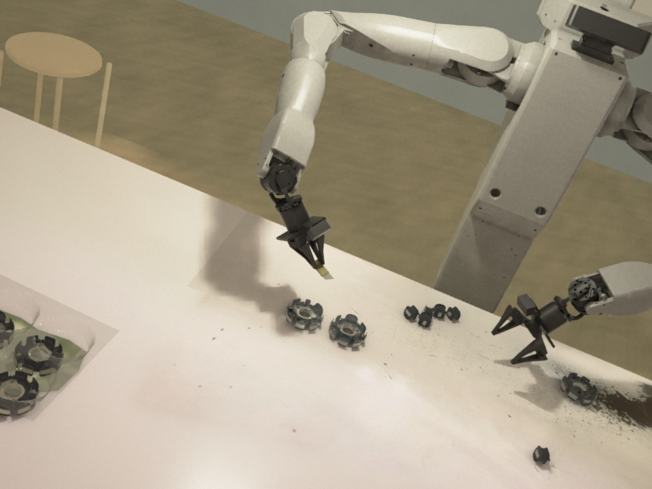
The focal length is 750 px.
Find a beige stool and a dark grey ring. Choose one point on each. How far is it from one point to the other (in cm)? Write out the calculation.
Beige stool: pixel (69, 72), depth: about 284.4 cm
Dark grey ring: pixel (567, 383), depth: about 176.3 cm
Difference in the image plane: about 183.0 cm
Depth difference = 284.4 - 176.3 = 108.1 cm
Straight-line distance = sqrt(difference in the image plane^2 + depth difference^2) = sqrt(183.0^2 + 108.1^2) = 212.5 cm
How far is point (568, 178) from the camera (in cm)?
179.8
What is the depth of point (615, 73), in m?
1.653
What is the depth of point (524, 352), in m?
1.656
